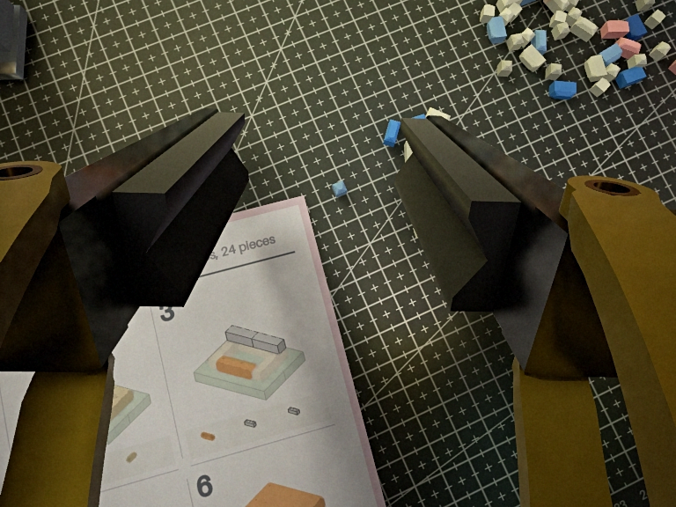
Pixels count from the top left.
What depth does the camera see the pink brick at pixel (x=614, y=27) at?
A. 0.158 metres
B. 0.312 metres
A
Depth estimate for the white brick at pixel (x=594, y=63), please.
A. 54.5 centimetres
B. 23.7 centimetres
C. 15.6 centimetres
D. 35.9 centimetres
C
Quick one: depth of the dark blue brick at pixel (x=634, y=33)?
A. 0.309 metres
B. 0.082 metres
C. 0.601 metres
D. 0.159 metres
D
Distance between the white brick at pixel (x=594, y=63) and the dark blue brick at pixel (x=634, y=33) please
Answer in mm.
21 millimetres
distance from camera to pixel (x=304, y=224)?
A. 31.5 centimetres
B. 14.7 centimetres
B
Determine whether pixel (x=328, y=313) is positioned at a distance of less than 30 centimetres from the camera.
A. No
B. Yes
B
